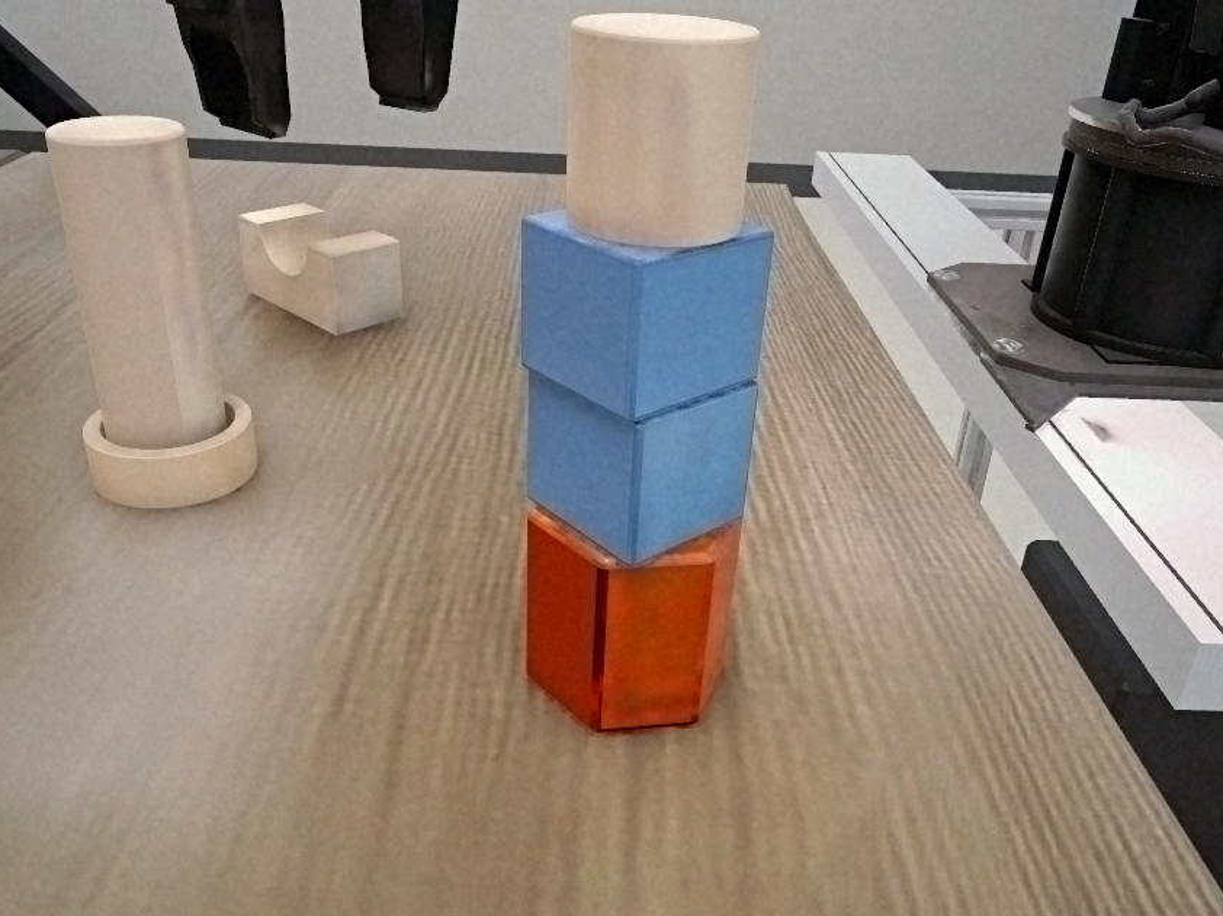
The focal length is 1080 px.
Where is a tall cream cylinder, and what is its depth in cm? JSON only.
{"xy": [159, 383], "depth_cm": 26.4}
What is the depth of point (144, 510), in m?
0.272
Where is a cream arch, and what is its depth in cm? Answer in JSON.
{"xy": [288, 246], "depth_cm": 39.8}
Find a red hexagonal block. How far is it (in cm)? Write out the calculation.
Pixel: (644, 658)
Edge pixels: (525, 615), (729, 629)
Span in pixels = √((729 − 525)² + (629 − 615)²) = 204 px
True span ≈ 4.1 cm
Depth = focal length × true span ÷ span in pixels = 1080 × 4.1 ÷ 204 = 21.7 cm
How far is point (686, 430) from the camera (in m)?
0.182
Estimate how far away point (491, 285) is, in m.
0.431
